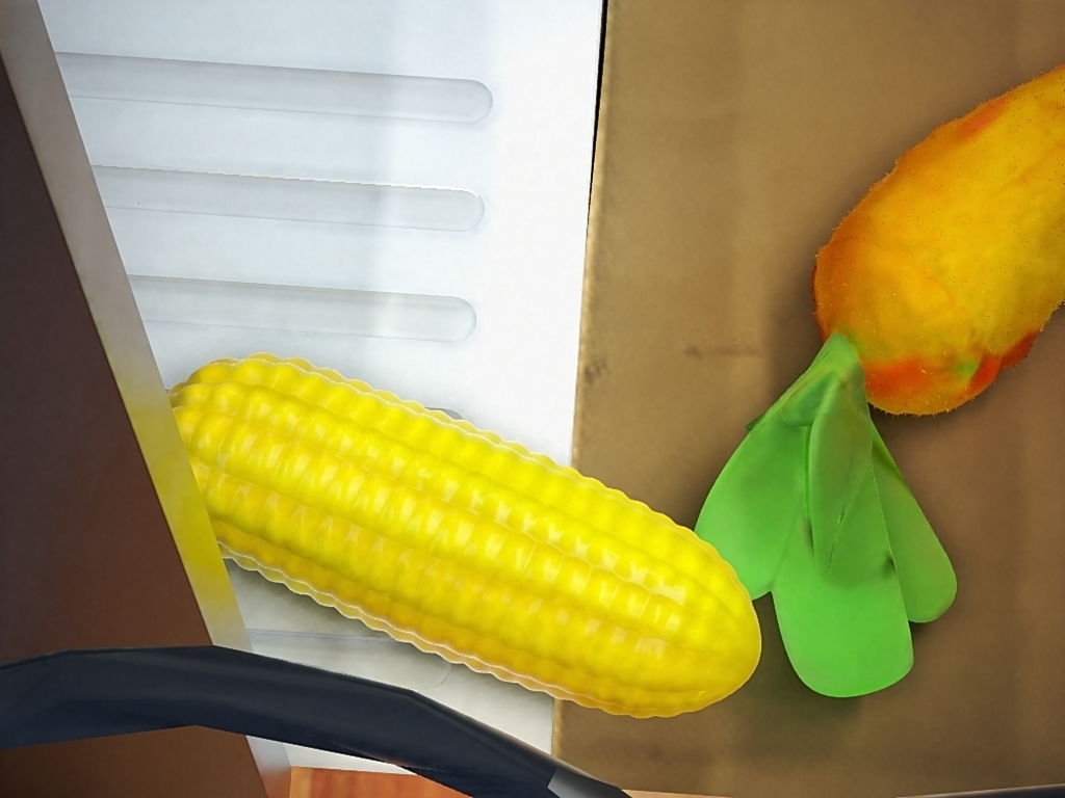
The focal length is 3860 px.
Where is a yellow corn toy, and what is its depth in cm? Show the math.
Pixel: (431, 578)
Endpoints: (414, 644), (501, 438)
Apparent span = sqrt((501 - 414)^2 + (644 - 438)^2) = 224 px
Real span ≈ 3.2 cm
Distance = focal length * real span / apparent span = 3860 * 3.2 / 224 = 55.1 cm
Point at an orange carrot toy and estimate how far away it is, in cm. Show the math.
Pixel: (816, 473)
Endpoints: (785, 648), (1044, 72)
Apparent span = sqrt((1044 - 785)^2 + (648 - 72)^2) = 632 px
Real span ≈ 11.3 cm
Distance = focal length * real span / apparent span = 3860 * 11.3 / 632 = 69.0 cm
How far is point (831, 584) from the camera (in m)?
0.642
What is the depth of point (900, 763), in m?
0.655
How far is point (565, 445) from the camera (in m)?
0.577
